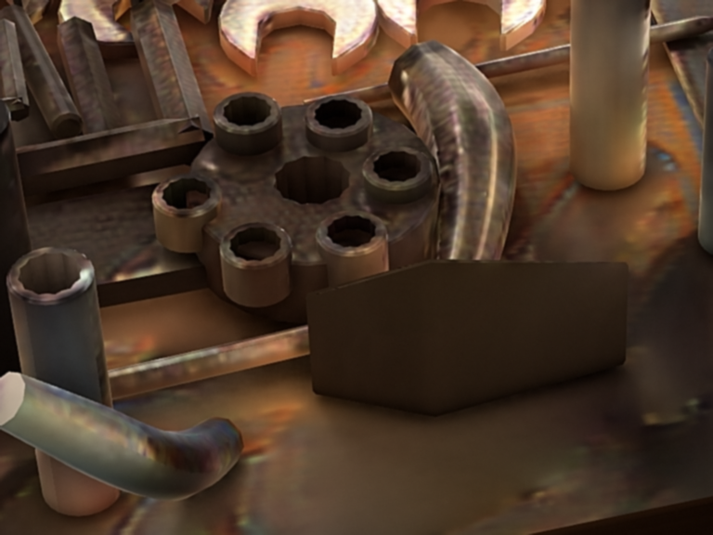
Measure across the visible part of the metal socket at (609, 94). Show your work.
Real size ≈ 1.8 cm
Edges: (570, 94), (647, 95)
Apparent size = √((647 - 570)² + (95 - 94)²) = 77 px
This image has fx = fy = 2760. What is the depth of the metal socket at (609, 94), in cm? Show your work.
Distance = focal length × real size / apparent size = 2760 × 1.8 / 77 = 64.5 cm
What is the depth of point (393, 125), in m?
0.640
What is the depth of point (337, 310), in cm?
58.0
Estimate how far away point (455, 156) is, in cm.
62.9
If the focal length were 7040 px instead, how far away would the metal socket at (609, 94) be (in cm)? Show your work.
Distance = focal length × real size / apparent size = 7040 × 1.8 / 77 = 164.6 cm
